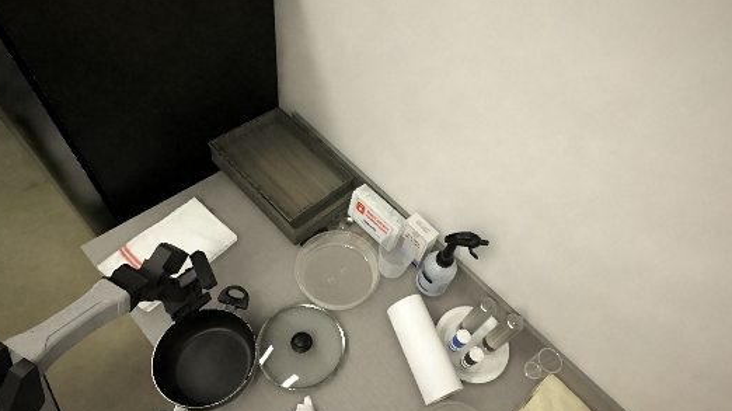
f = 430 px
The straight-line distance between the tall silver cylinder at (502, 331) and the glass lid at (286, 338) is 23.3 in.
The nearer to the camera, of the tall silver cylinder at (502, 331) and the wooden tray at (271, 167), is the tall silver cylinder.
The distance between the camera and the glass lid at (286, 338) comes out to 46.9 in.
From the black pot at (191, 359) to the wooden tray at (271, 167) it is 25.7 in.
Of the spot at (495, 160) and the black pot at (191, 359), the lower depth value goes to the spot at (495, 160).
